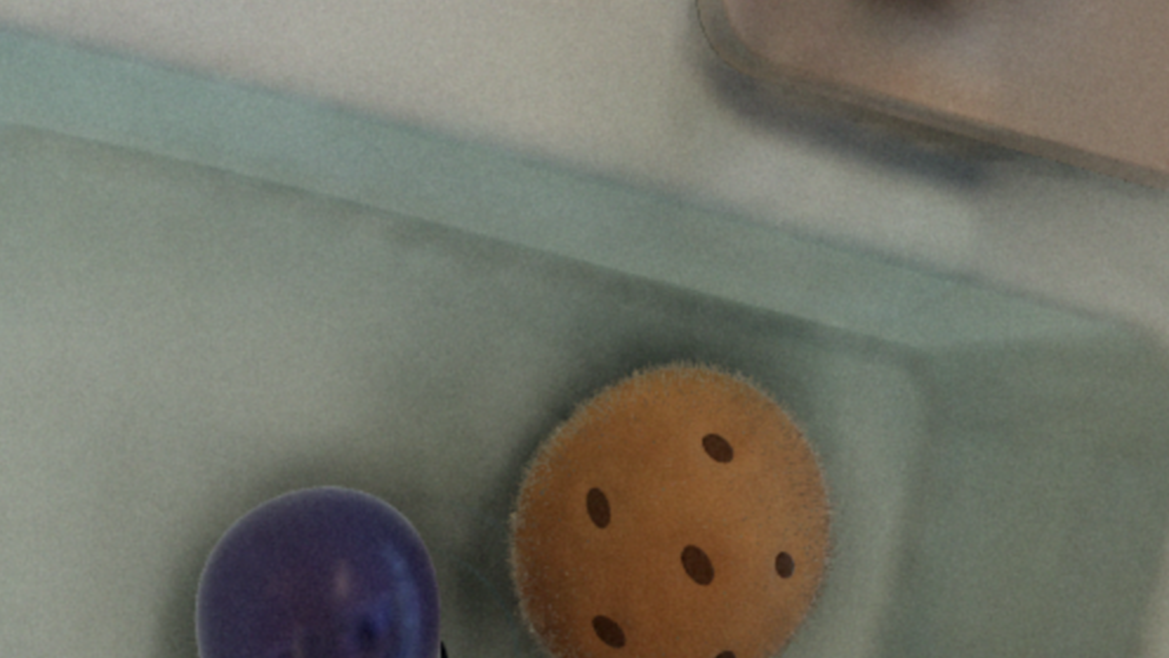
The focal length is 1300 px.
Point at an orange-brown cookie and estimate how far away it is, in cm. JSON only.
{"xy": [668, 477], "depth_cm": 20.7}
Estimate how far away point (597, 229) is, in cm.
19.9
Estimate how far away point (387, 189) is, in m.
0.202
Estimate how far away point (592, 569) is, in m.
0.209
